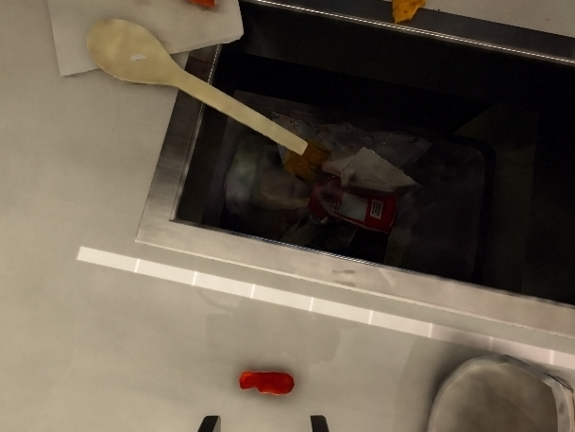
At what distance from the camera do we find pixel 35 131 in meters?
0.16

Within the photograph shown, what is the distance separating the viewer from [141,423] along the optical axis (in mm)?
142

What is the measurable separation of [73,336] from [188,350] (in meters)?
0.07

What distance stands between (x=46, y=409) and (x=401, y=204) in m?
0.70

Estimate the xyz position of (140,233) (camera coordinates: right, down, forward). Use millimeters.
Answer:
(-86, 10, 153)

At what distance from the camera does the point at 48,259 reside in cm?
15.1

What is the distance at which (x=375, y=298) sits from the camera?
153 mm

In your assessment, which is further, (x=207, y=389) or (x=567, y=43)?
(x=567, y=43)

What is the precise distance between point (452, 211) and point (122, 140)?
522 millimetres

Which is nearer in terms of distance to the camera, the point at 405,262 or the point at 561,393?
the point at 561,393

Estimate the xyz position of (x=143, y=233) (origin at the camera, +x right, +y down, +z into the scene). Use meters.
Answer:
(-0.085, 0.010, 0.153)

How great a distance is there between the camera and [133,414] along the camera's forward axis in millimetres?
142

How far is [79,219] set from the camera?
154 millimetres

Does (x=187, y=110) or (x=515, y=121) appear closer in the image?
(x=187, y=110)

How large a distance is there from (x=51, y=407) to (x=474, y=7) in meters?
0.35

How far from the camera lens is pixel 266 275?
0.15 meters

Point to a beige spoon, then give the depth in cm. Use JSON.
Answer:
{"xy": [120, 41], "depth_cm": 16.3}

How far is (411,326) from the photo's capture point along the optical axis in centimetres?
15.2
